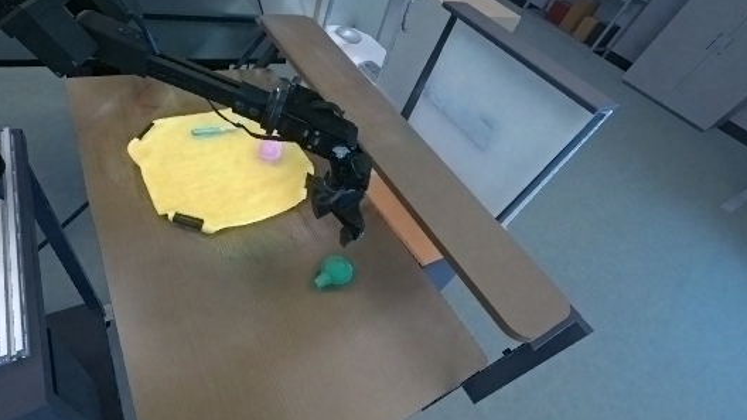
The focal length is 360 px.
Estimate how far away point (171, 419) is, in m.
0.39
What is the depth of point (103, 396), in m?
0.87
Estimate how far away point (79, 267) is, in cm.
85.2
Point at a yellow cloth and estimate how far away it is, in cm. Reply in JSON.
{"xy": [167, 149], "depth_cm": 64.5}
